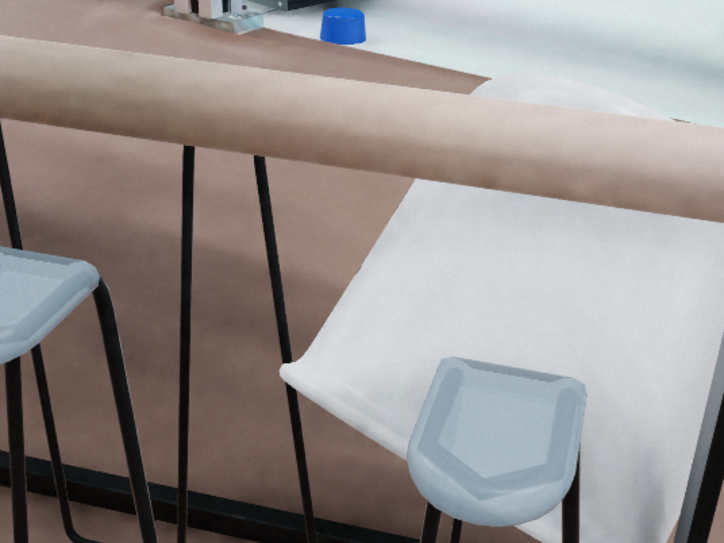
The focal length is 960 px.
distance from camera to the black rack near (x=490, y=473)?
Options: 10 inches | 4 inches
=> 4 inches
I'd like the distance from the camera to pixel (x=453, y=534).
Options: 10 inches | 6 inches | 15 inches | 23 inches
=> 10 inches
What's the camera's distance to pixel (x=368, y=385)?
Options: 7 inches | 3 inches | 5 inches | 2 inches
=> 7 inches
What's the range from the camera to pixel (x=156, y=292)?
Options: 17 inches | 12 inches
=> 17 inches
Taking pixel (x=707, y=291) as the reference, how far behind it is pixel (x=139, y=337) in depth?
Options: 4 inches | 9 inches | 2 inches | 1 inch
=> 9 inches
